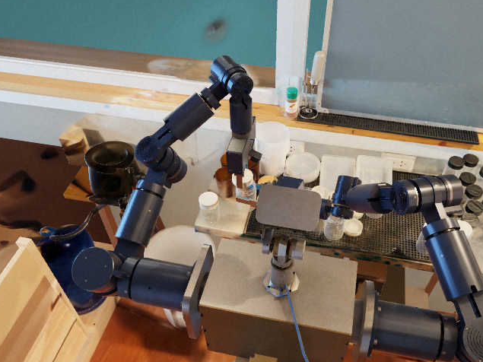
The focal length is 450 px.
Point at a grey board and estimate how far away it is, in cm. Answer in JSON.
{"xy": [376, 58], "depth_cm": 143.8}
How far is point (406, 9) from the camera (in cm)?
131.6
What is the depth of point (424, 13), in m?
1.313
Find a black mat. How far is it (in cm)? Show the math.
Position in the image: (417, 131)
Endpoints: (298, 114), (479, 138)
Span in pixels = √((479 - 298)² + (138 - 114)²) = 183 px
Real span ≈ 62.1 cm
Depth = focal length · real span / span in pixels = 450 · 62.1 / 183 = 152.7 cm
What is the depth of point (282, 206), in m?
0.777
